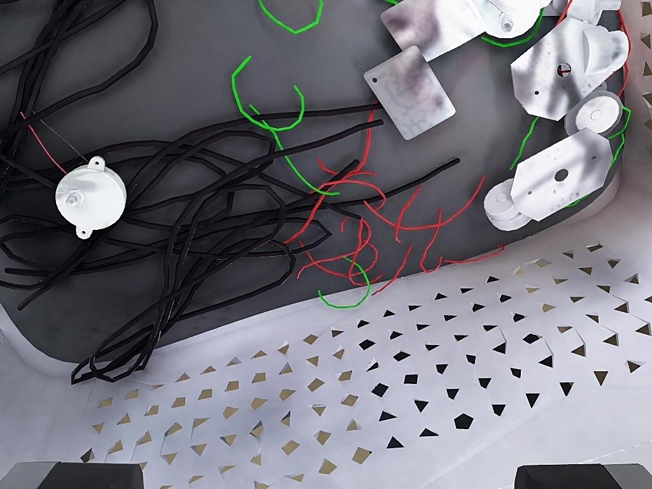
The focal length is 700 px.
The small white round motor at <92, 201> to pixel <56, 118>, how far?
Approx. 5.2 cm

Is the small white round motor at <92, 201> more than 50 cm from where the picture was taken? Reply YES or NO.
NO

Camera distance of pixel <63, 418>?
Approx. 47.8 cm

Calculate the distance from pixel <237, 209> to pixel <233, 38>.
Approx. 10.1 cm

